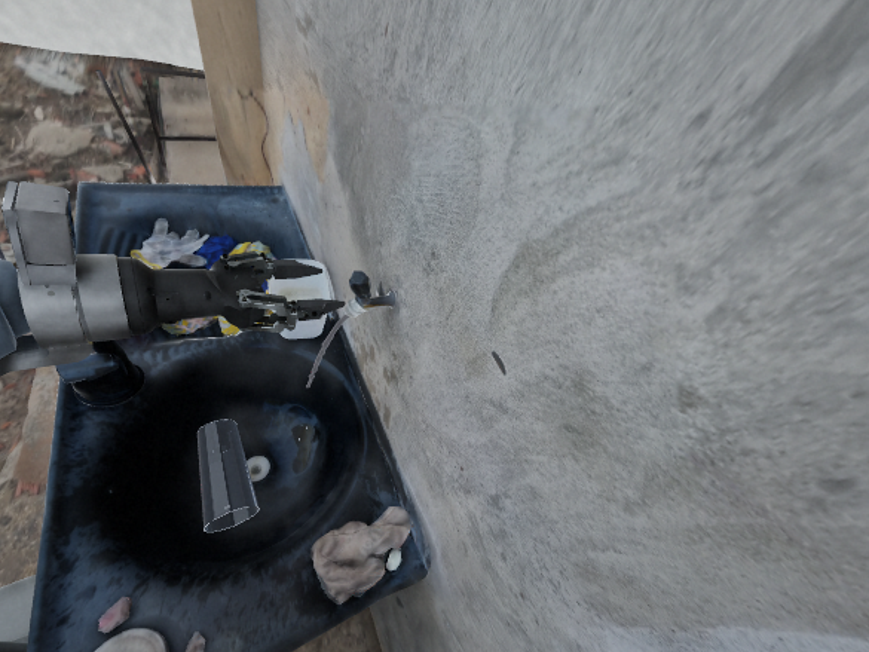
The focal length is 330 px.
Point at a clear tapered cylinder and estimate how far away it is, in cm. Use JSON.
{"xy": [216, 461], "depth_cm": 67.4}
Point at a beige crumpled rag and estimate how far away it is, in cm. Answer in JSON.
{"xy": [355, 545], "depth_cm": 54.2}
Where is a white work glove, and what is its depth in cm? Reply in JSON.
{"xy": [158, 250], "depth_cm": 88.4}
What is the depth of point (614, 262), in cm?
19.6
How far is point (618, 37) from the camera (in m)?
0.173
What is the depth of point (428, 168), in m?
0.346
